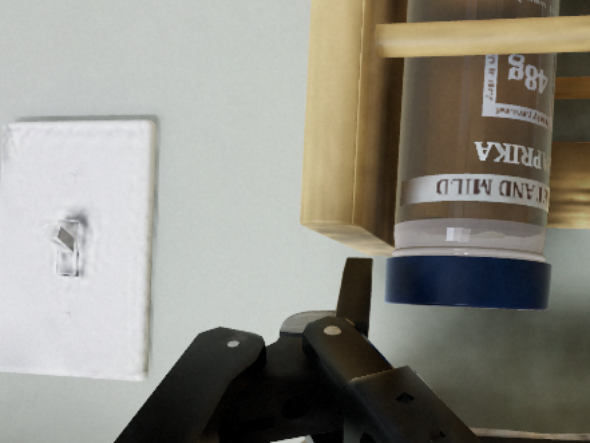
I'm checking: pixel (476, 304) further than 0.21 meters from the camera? No
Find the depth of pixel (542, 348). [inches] 8.7 inches
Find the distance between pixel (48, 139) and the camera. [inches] 11.4 inches
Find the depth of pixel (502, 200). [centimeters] 15.9 centimeters
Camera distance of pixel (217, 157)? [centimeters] 27.0 centimeters
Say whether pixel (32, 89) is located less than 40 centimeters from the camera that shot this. Yes
